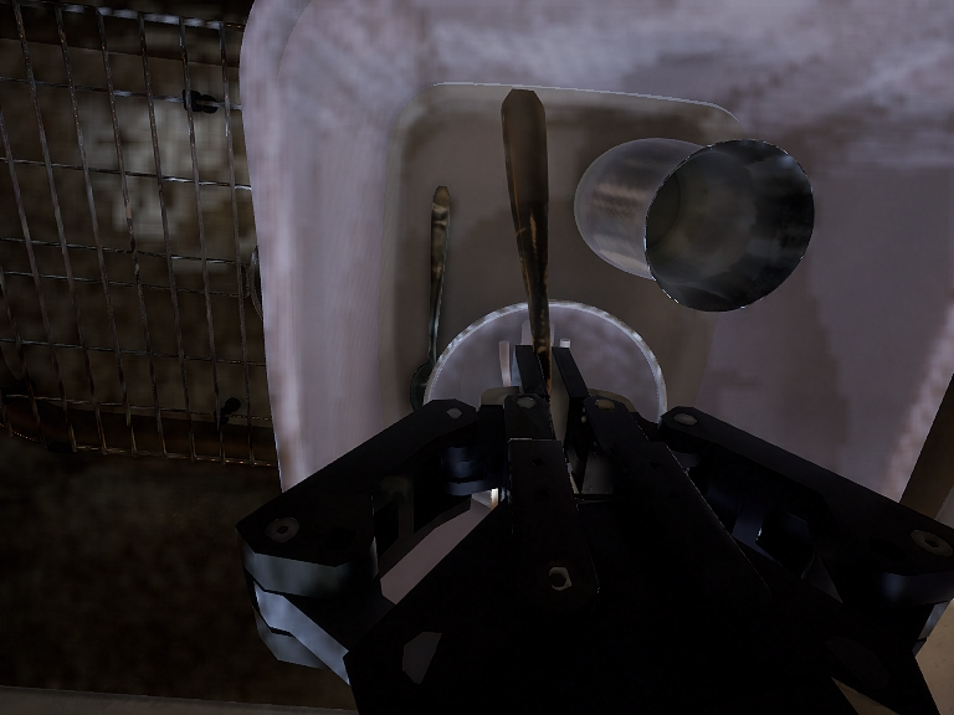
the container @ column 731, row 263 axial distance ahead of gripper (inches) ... 4
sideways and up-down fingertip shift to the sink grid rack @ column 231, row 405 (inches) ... left by 10 / down by 6
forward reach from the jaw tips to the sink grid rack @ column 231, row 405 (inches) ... 10
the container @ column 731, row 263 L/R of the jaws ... right
